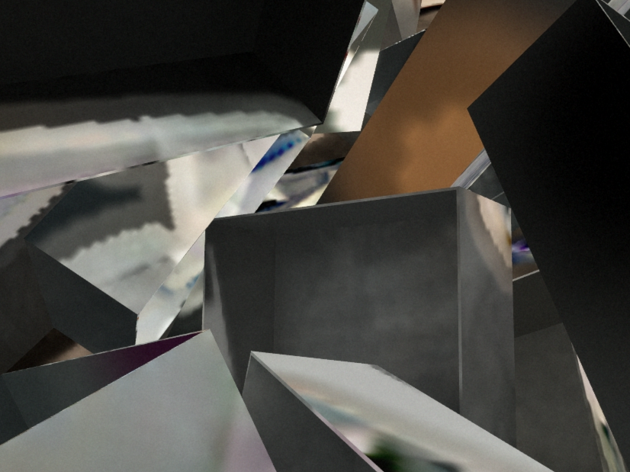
**Question:** How far back from the lens is the surface at (103, 99)? Tell me briefly.
**Answer:** Maybe 8.5 inches.

**Question:** I'd like to know the distance between the surface at (345, 423) and the surface at (46, 332). Tell me briefly.
**Answer:** I'd say 14.7 inches.

**Question:** what is the distance from camera to the surface at (46, 332) minus the distance to the surface at (255, 264)
Tell me briefly.
**Answer:** 5.8 inches behind.

**Question:** What's the distance from my viewpoint to the surface at (391, 348)? Tell me briefly.
**Answer:** 11.1 inches, roughly.

**Question:** The surface at (204, 172) and the surface at (345, 423): which one is nearer to the camera? Tell me briefly.
**Answer:** The surface at (345, 423) is in front.

